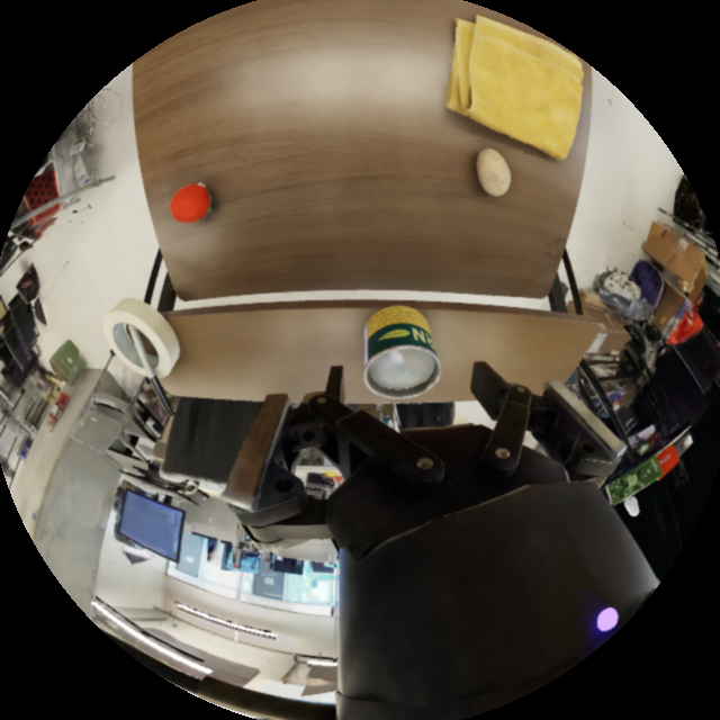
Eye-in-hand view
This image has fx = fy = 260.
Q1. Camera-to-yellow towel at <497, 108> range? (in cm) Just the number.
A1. 15.5

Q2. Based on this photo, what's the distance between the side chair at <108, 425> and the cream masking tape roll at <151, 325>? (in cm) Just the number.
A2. 158.5

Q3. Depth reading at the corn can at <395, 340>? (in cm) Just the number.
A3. 19.5

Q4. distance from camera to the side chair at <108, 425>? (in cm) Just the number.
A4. 99.8

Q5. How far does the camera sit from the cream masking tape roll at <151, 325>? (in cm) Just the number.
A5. 21.1

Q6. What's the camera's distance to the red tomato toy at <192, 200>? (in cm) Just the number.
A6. 21.6

